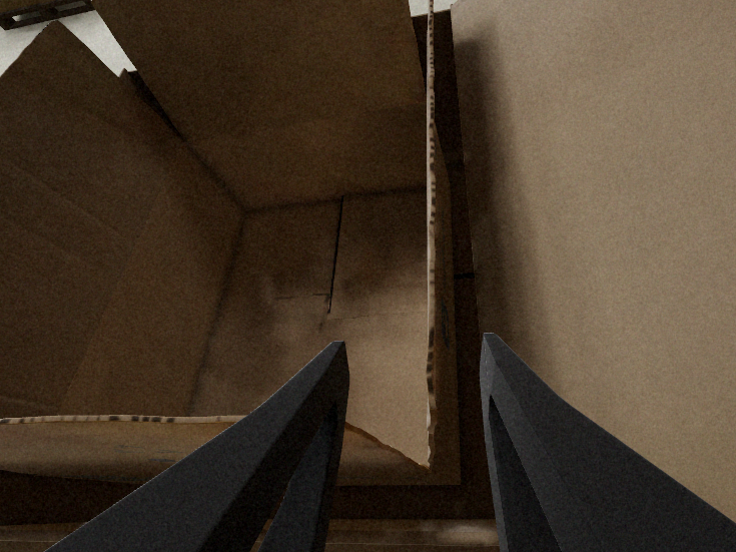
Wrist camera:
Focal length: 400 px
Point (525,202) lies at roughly 26.5cm from the camera.
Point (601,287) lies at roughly 20.2cm from the camera.
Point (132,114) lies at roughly 56.1cm from the camera.
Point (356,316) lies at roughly 58.3cm from the camera.
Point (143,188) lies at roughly 56.2cm from the camera.
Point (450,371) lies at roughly 44.2cm from the camera.
